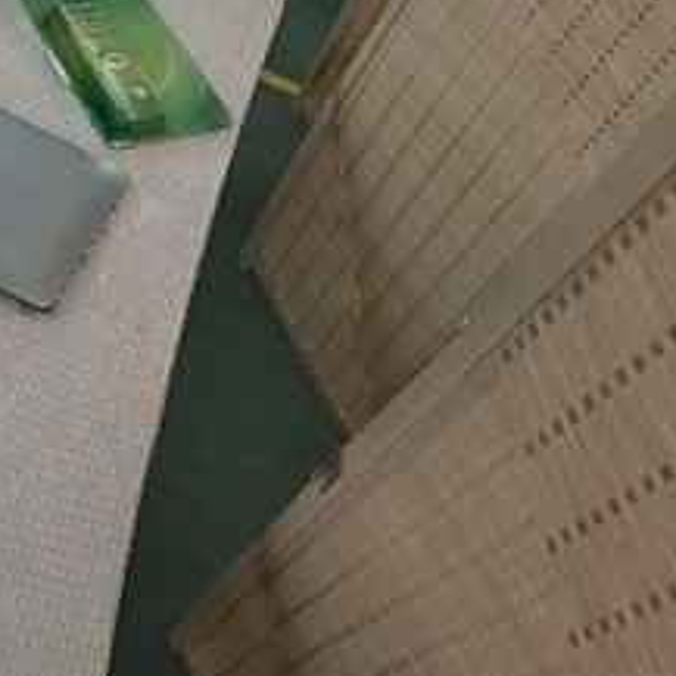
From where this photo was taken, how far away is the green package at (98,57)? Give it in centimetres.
92.9 centimeters
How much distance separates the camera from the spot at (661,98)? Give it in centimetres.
94.5 centimeters
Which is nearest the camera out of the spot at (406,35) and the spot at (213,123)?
The spot at (213,123)
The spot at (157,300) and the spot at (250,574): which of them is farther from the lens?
The spot at (250,574)
